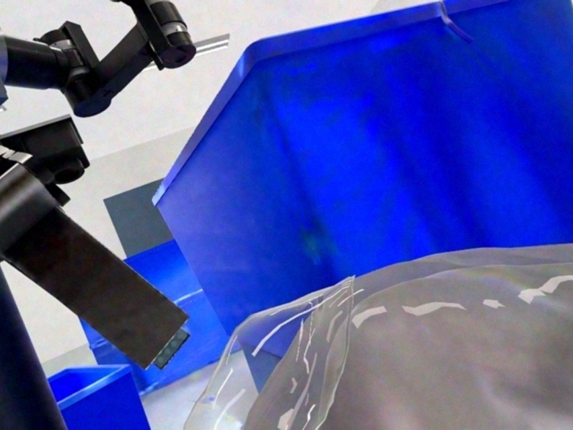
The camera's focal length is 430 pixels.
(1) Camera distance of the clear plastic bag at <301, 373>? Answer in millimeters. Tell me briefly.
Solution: The clear plastic bag at <301, 373> sits about 177 millimetres away.
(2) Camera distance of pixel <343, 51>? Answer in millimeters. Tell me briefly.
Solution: Pixel <343, 51> sits about 424 millimetres away.
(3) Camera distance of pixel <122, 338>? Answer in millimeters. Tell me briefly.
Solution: Pixel <122, 338> sits about 151 millimetres away.
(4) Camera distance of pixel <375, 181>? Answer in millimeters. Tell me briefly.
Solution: Pixel <375, 181> sits about 426 millimetres away.
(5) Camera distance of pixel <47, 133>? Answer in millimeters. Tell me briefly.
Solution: Pixel <47, 133> sits about 209 millimetres away.
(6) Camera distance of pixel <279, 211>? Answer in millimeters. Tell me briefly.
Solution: Pixel <279, 211> sits about 456 millimetres away.
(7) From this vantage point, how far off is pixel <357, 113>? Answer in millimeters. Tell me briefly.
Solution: Pixel <357, 113> sits about 424 millimetres away.
